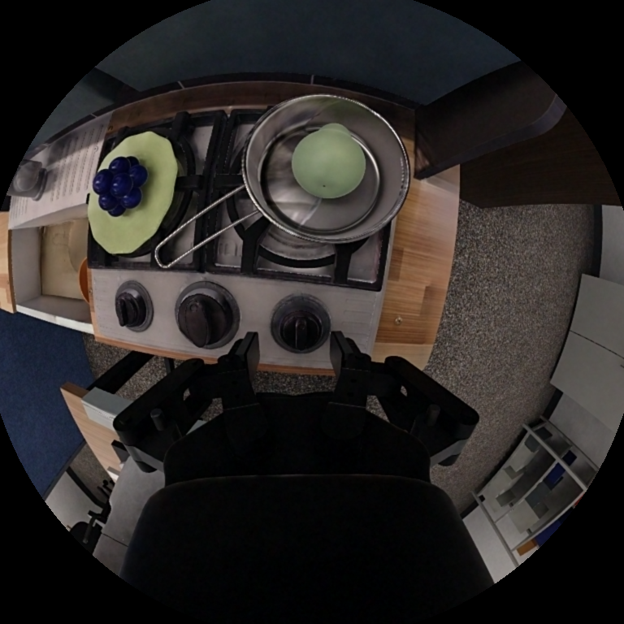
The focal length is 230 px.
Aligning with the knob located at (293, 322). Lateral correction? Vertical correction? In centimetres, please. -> Left: 0.0 cm / up: 1.2 cm
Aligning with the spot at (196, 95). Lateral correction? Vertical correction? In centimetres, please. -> Left: 9.5 cm / up: 22.9 cm
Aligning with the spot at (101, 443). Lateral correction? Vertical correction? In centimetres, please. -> Left: 37.1 cm / down: 23.1 cm
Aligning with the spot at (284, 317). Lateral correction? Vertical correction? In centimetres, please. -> Left: 0.7 cm / up: 1.4 cm
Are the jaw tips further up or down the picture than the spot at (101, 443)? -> Up
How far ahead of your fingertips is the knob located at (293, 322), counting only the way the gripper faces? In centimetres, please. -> 1.8 cm
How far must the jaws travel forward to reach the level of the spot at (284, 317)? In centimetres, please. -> 2.2 cm
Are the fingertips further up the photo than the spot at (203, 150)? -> No
